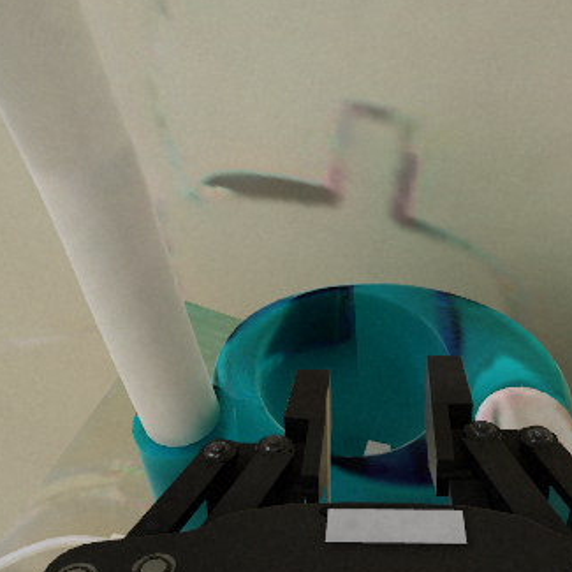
The image puts the spot at x=74, y=231 at a depth of 14.3 centimeters.
The camera sees the spot at x=548, y=470 at a depth of 13.4 centimeters.
Relative to the camera, the spot at x=48, y=134 sits at a depth of 12.7 centimeters.
As far as I can tell, the spot at x=433, y=345 is 20.8 centimeters from the camera.
